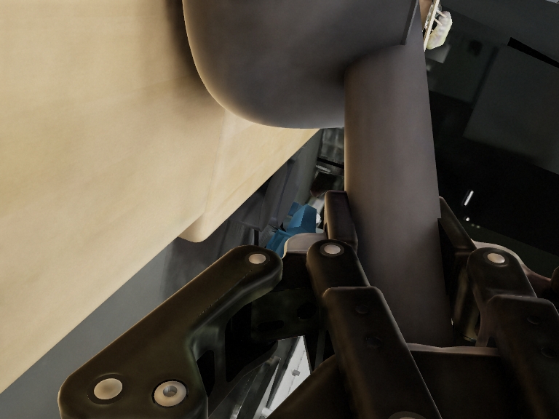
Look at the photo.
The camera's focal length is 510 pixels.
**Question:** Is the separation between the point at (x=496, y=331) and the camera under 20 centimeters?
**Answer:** yes

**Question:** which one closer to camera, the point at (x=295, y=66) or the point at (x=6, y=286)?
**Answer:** The closer one is the point at (x=6, y=286).

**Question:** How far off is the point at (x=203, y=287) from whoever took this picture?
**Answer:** 10.8 centimeters from the camera.

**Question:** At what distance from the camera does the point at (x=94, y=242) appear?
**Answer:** Looks like 19.4 centimeters.

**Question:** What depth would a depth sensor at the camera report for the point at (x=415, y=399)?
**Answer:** Somewhere near 7.7 centimeters.

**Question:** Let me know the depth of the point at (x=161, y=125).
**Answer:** 21.6 centimeters, roughly.

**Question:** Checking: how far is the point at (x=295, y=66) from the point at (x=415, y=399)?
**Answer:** 13.6 centimeters or so.

